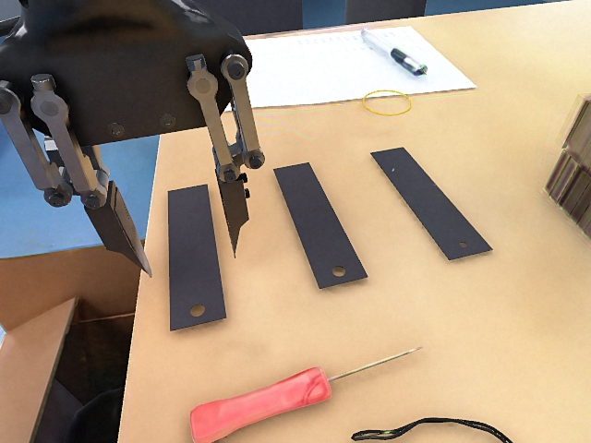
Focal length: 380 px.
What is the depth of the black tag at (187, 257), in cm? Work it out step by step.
Actual size ≈ 3.1 cm
Opposite edges: (169, 260), (216, 253)
Apparent size = √((216 − 169)² + (260 − 253)²) = 48 px
Depth = focal length × actual size ÷ apparent size = 380 × 3.1 ÷ 48 = 24.5 cm
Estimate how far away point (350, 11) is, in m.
1.11
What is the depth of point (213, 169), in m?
0.33
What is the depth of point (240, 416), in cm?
17.3
